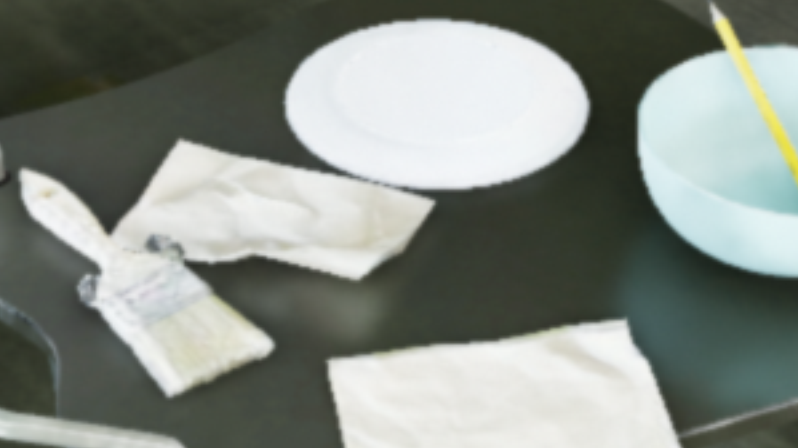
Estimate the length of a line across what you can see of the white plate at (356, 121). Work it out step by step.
Physical size ≈ 18.9 cm
Opposite edges: (286, 105), (586, 105)
Apparent size = 586 - 286 = 300 px
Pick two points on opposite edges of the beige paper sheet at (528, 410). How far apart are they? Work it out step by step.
Physical size ≈ 16.4 cm
Opposite edges: (342, 436), (658, 393)
Apparent size = sqrt((658 - 342)^2 + (436 - 393)^2) = 319 px
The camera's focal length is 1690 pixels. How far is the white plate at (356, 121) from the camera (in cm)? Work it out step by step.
Distance from the camera = focal length * physical size / apparent size = 1690 * 18.9 / 300 = 106.5 cm
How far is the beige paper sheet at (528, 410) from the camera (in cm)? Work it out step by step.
Distance from the camera = focal length * physical size / apparent size = 1690 * 16.4 / 319 = 86.9 cm
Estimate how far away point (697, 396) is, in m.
0.866
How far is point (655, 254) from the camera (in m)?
0.955
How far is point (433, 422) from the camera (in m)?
0.847
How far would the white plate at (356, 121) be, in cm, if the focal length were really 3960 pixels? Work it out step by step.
Distance from the camera = focal length * physical size / apparent size = 3960 * 18.9 / 300 = 249.5 cm
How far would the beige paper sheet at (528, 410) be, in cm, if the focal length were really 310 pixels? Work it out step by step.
Distance from the camera = focal length * physical size / apparent size = 310 * 16.4 / 319 = 15.9 cm
